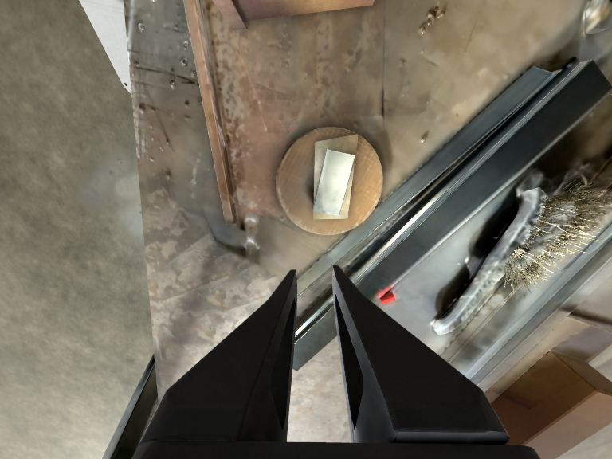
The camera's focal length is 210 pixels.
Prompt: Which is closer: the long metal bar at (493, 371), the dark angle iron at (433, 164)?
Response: The dark angle iron

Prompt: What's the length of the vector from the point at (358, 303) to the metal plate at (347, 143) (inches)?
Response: 9.0 inches

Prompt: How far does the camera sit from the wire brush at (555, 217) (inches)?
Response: 10.2 inches

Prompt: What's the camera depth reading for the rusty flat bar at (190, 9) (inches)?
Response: 8.6 inches

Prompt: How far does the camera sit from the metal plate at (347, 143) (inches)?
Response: 10.1 inches

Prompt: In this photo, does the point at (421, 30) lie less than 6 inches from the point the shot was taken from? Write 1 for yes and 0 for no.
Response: 0

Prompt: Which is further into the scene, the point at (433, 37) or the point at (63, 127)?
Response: The point at (63, 127)

